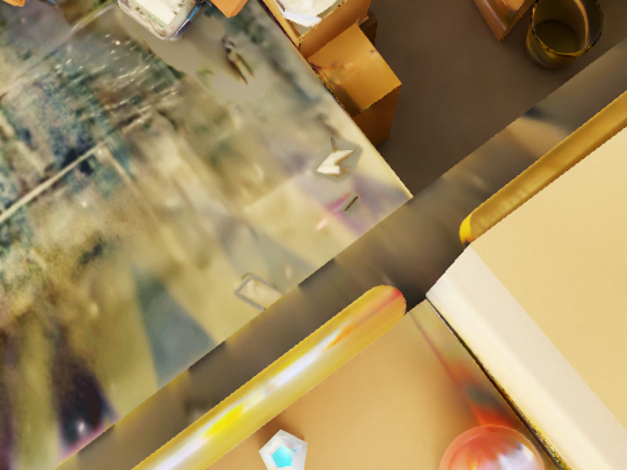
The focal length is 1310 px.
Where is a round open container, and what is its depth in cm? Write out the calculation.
Location: (583, 20)
Edge pixels: (527, 35), (600, 35)
Size in pixels = 600 - 527 = 73 px
Physical size ≈ 21.4 cm
Depth = focal length × physical size / size in pixels = 1310 × 21.4 / 73 = 384.0 cm
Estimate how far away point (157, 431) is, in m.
2.917
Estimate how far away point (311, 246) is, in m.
3.234
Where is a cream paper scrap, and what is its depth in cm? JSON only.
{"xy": [332, 169], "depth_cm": 325.6}
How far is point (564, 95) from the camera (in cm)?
300.7
